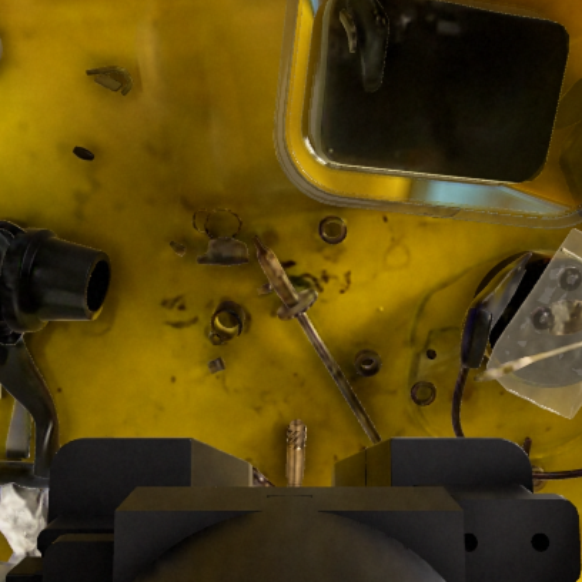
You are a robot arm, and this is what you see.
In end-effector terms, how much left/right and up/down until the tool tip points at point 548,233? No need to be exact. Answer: 10 cm right / 9 cm up.
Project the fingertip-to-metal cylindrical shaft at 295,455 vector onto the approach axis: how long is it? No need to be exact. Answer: About 5 cm.
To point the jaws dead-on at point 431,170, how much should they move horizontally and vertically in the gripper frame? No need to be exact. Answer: 5 cm right / 11 cm up.
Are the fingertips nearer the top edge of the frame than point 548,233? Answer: No.
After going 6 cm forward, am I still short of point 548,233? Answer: No.
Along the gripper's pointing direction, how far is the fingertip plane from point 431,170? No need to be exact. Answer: About 1 cm.
